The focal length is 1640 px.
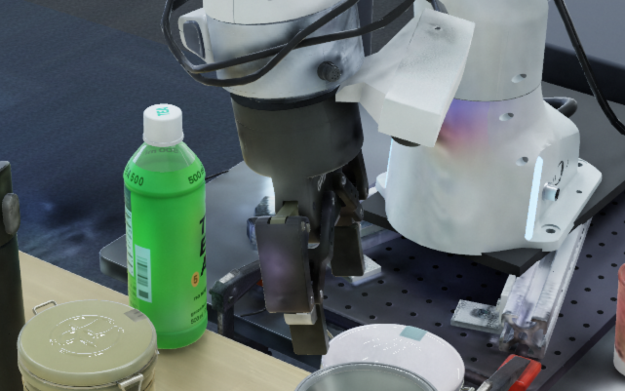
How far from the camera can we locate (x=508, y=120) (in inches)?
54.48

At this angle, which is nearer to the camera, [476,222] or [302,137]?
[302,137]

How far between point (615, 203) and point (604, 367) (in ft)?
0.840

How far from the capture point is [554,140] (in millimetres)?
1443

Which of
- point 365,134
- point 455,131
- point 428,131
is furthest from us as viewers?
point 365,134

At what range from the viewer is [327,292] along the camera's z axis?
4.769ft

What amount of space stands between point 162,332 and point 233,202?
10.98 inches

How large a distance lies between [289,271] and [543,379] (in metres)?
0.452

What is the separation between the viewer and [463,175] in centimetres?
140.1

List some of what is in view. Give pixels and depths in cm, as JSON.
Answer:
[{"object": "green tea bottle", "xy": [160, 215], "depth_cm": 130.5}]

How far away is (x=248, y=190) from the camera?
1.633 m

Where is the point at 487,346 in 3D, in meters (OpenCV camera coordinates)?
(0.147, 0.127, 1.386)

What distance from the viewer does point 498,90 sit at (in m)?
1.365

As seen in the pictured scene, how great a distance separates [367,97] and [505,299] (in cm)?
48.7

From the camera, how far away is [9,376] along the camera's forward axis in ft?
3.999

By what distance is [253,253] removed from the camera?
5.027 feet

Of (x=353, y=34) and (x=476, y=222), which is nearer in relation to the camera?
(x=353, y=34)

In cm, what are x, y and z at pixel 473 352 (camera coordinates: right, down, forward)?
(13.4, 13.1, 137.8)
